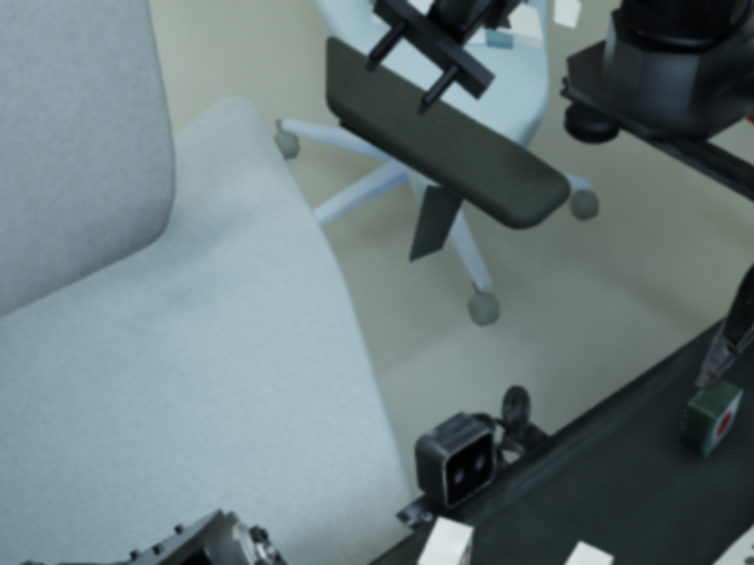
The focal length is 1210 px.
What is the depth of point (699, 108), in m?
1.091
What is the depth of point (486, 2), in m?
0.843
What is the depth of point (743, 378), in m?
0.871
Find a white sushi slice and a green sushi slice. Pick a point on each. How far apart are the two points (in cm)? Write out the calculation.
White sushi slice: at (446, 548), depth ~ 69.6 cm
Green sushi slice: at (722, 403), depth ~ 79.6 cm
Offset across the image ~ 19.9 cm
Depth offset = 79.6 - 69.6 = 10.0 cm
Distance = sqrt(offset across the image**2 + depth offset**2) = sqrt(19.9**2 + 10.0**2) = 22.3 cm
